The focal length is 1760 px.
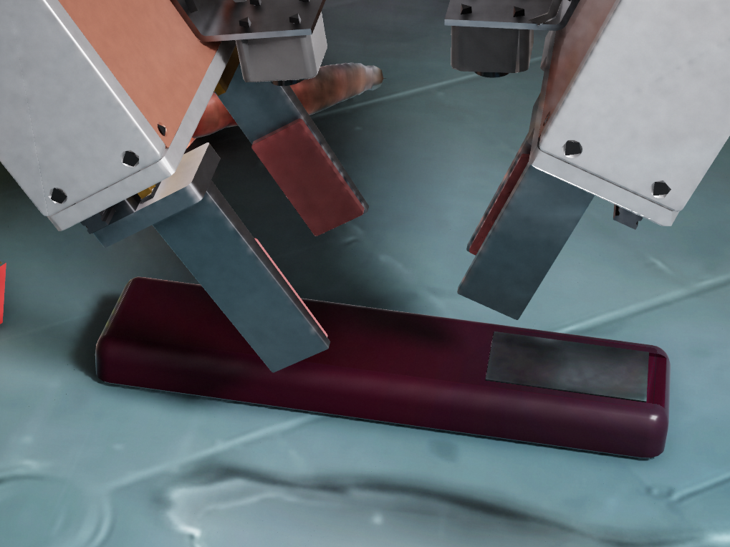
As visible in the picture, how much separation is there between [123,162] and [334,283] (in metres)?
0.19

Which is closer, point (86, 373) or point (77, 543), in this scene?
point (77, 543)

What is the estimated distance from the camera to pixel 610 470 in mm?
592

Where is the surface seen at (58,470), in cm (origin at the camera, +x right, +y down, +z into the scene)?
(-10.1, 6.5, 57.9)

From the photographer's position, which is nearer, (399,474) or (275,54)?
(275,54)

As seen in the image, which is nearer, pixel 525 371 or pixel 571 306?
pixel 525 371

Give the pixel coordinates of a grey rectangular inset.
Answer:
(617, 376)

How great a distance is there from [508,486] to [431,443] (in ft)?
0.11

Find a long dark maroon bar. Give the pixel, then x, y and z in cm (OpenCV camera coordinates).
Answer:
(157,314), at (-7.3, 1.5, 62.3)

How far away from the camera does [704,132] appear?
1.536 ft

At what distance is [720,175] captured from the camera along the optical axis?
0.76 m

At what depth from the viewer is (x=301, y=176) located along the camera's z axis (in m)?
0.63

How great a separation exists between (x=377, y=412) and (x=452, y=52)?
5.26 inches

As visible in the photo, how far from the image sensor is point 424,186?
0.74 meters

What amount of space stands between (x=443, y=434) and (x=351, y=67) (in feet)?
0.74

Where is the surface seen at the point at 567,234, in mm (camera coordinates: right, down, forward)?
(64, -12, 561)

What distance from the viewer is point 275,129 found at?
24.45 inches

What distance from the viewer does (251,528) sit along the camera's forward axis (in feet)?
1.84

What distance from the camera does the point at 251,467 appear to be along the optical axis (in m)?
0.58
